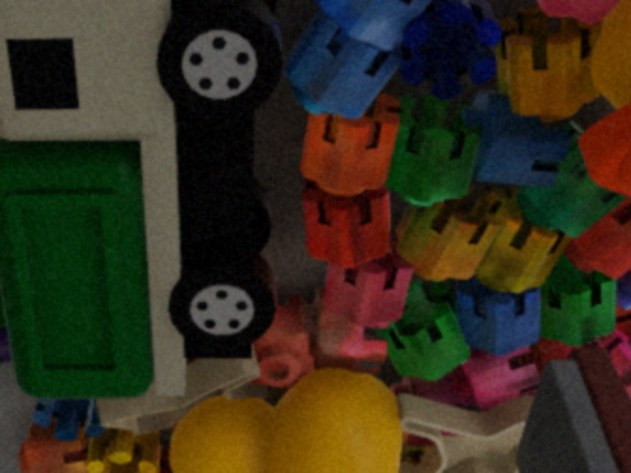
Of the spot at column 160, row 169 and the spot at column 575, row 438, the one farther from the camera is the spot at column 160, row 169.
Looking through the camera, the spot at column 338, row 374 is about 9.7 in away.
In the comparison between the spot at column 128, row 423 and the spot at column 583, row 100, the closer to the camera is the spot at column 583, row 100.
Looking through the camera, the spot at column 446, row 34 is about 8.4 in away.
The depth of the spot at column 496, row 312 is 9.4 in.
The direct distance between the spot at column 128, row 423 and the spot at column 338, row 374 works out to 2.0 in.
